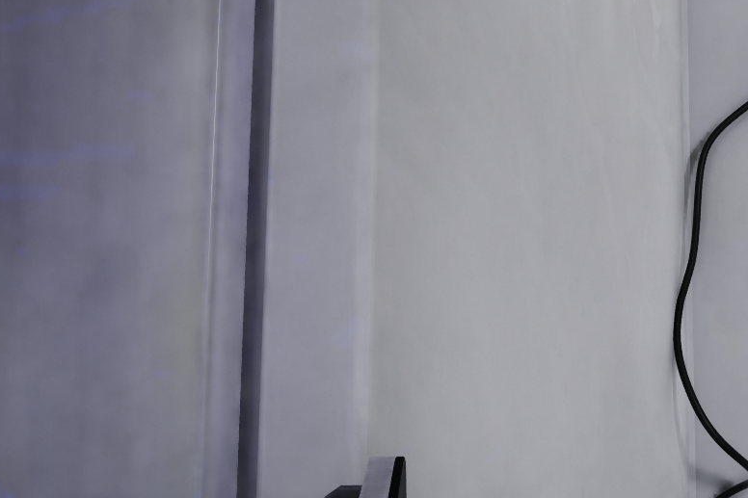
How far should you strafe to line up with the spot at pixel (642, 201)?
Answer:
0.098 m right
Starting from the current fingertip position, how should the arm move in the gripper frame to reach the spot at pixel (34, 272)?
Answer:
0.182 m left, 0.019 m up, 0.123 m forward
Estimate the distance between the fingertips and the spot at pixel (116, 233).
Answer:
0.187 m
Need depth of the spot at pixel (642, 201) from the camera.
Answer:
0.570 m
